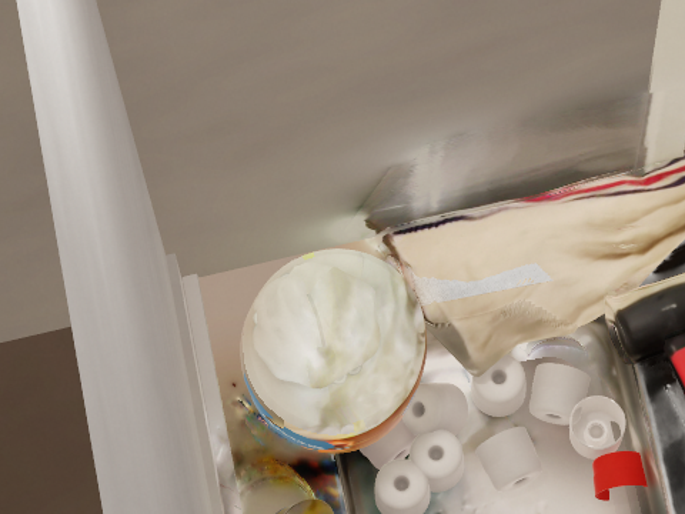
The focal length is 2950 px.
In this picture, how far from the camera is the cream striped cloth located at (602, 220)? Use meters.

3.17m

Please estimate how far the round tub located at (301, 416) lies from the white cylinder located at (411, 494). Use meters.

0.21m

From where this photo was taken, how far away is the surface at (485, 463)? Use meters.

3.20m

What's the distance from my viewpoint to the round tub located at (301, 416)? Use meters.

3.02m

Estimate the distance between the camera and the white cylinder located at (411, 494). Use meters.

3.18m

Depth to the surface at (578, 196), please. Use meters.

3.18m

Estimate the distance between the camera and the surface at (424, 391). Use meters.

3.20m

